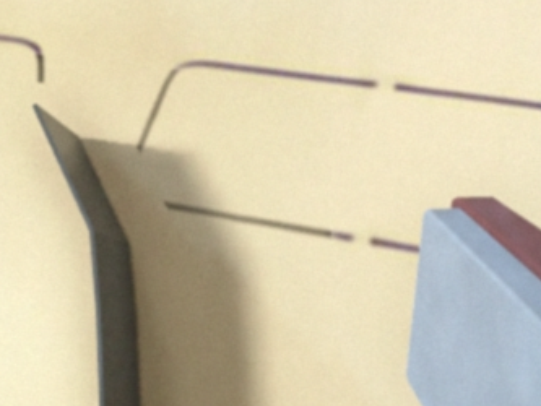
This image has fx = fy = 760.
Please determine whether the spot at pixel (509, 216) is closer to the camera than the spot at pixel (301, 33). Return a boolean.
true
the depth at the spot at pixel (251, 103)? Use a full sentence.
The z-distance from the camera to the spot at pixel (251, 103) is 15.1 cm.
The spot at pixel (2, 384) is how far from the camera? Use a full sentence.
The spot at pixel (2, 384) sits 14.6 cm from the camera.
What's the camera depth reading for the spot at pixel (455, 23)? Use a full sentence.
The image puts the spot at pixel (455, 23) at a depth of 15.1 cm.
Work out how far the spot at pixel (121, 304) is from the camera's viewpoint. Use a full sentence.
Seen from the camera, the spot at pixel (121, 304) lies at a depth of 13.6 cm.
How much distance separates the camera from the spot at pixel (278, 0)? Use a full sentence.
The camera sees the spot at pixel (278, 0) at a depth of 15.4 cm.
